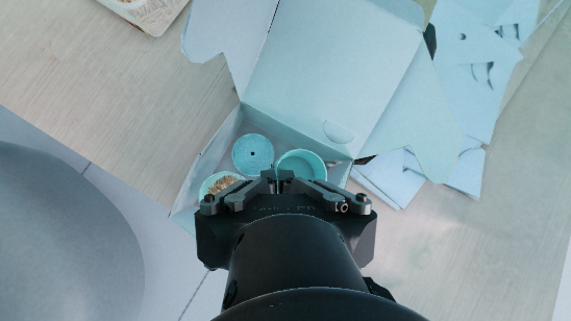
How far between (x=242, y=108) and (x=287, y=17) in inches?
3.77

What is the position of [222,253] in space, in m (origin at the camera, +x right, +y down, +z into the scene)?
(-0.030, 0.041, 0.105)

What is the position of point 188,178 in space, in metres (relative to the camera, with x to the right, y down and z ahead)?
(-0.093, 0.016, 0.209)

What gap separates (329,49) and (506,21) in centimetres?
29.0

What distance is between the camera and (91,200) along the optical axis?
40.9 centimetres

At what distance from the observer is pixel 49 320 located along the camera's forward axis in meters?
0.28

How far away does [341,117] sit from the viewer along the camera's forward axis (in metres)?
0.22

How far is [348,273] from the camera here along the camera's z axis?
0.225ft

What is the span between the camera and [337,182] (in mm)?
243

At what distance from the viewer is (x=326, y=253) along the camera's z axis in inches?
2.86

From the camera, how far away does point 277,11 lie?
8.05 inches

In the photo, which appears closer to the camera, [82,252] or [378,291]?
[378,291]

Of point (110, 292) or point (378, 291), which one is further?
point (110, 292)

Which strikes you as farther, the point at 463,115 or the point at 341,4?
the point at 463,115

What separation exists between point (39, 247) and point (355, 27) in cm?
46.9

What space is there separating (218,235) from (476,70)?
37.8cm

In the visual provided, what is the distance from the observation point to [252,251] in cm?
7.7
